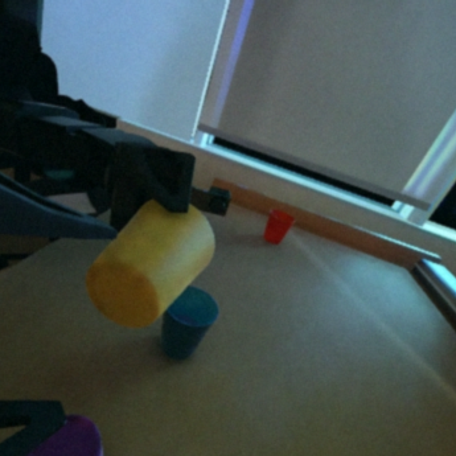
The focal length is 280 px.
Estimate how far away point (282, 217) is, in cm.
84.4
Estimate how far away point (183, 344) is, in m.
0.372
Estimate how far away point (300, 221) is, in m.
1.003
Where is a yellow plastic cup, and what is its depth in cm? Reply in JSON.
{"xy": [143, 288], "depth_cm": 16.6}
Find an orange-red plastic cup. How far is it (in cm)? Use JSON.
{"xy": [282, 228], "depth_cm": 78.8}
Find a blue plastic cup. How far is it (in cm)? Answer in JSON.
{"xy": [185, 312], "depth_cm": 42.8}
